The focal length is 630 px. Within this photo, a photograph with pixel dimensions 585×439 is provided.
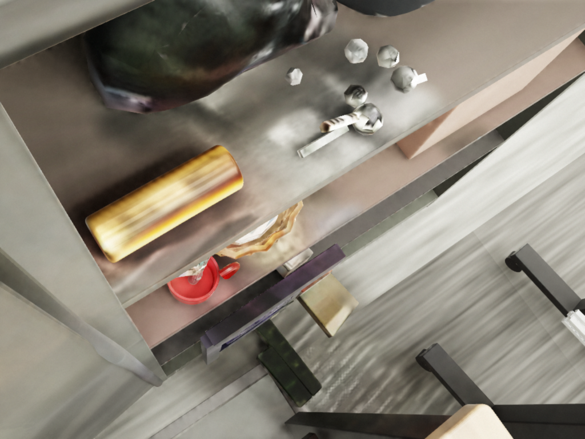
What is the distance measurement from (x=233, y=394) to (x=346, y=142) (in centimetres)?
116.9

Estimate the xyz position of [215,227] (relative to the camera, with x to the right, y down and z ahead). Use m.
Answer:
(-0.063, 0.006, 0.513)

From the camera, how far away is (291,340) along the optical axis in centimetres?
165.9

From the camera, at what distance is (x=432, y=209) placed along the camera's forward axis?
1843 mm

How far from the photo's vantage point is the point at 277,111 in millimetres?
552

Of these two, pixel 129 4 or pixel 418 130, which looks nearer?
pixel 129 4

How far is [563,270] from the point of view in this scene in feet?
6.093

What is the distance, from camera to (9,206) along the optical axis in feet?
0.737

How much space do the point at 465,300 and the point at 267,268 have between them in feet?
3.434

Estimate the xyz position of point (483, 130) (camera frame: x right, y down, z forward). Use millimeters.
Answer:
(304, -142, 1009)

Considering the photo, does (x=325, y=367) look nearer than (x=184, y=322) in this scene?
No

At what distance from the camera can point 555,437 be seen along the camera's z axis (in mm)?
1327

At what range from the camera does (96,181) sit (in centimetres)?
50.7

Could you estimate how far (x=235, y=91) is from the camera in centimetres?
55.1

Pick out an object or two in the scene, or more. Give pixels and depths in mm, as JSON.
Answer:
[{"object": "yellow cylinder", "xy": [165, 204], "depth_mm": 468}]

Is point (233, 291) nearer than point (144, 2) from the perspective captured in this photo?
No

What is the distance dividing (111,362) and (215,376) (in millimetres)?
967

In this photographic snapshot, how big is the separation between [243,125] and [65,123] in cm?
14.6
